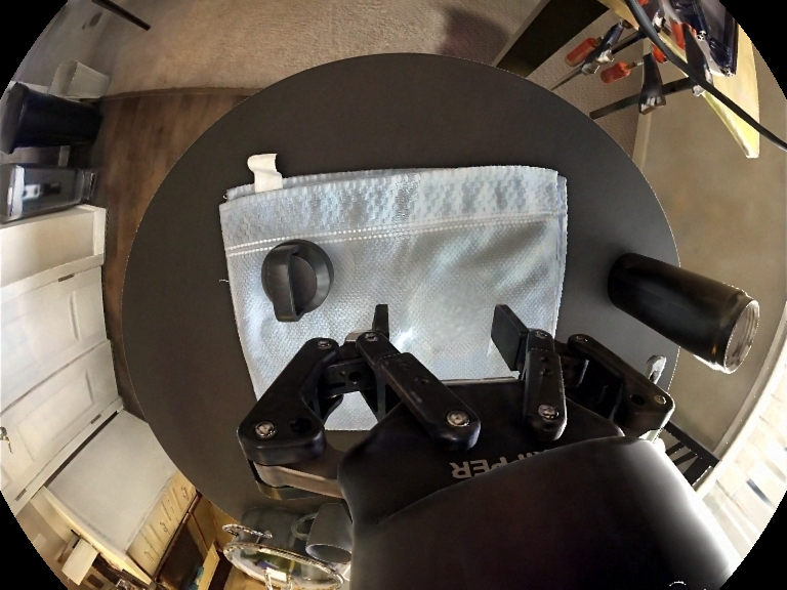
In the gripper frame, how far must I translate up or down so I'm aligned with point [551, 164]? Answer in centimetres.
up: 11.1 cm
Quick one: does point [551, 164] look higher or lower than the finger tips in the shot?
higher
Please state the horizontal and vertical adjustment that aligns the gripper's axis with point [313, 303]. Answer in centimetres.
left: 10.6 cm, then down: 4.1 cm
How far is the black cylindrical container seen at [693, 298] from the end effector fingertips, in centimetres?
approximately 27.0 cm
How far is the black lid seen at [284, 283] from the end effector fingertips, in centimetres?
approximately 15.3 cm
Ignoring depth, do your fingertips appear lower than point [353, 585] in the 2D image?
no
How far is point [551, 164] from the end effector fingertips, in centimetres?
approximately 27.1 cm
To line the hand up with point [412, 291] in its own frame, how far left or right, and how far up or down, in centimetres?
left: 0.2 cm, then down: 4.5 cm
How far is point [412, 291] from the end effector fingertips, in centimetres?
approximately 17.3 cm
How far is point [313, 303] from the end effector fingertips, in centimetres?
approximately 16.7 cm
